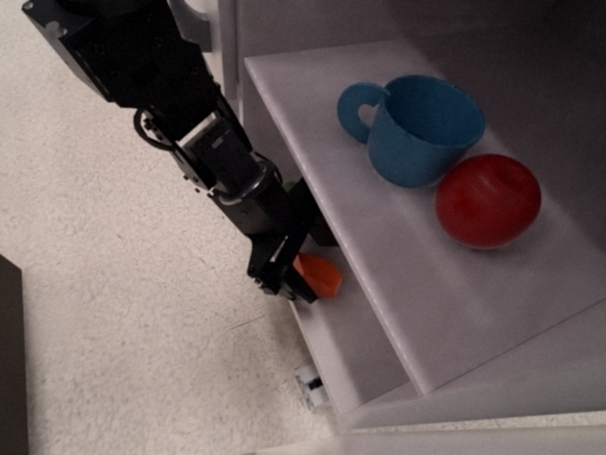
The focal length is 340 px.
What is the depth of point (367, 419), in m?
0.207
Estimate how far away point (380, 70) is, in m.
0.257
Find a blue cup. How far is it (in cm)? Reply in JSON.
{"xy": [407, 125], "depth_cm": 21.4}
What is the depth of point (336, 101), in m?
0.231
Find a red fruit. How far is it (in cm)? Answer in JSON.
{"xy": [469, 197], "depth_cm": 15.5}
